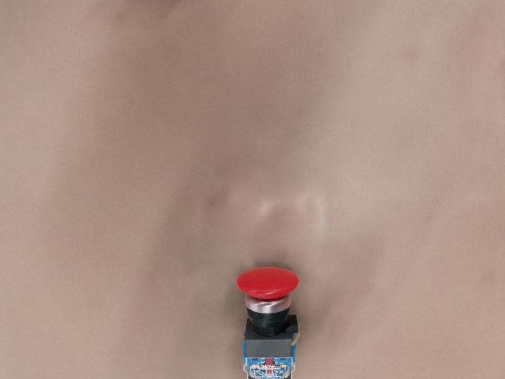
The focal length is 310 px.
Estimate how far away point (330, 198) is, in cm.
20.5
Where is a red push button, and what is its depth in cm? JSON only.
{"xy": [259, 286], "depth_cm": 17.7}
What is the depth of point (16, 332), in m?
0.23
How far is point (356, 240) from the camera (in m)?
0.21
